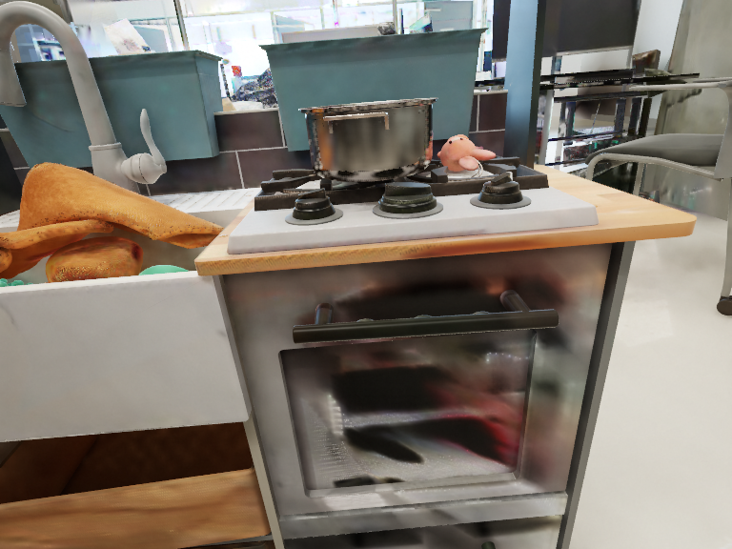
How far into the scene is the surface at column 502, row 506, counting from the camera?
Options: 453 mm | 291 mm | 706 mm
453 mm
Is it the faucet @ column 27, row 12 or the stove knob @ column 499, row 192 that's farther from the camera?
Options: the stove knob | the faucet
the faucet
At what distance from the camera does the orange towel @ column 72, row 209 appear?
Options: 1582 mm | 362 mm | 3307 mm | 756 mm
362 mm
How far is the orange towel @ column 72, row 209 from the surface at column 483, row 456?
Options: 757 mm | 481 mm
481 mm
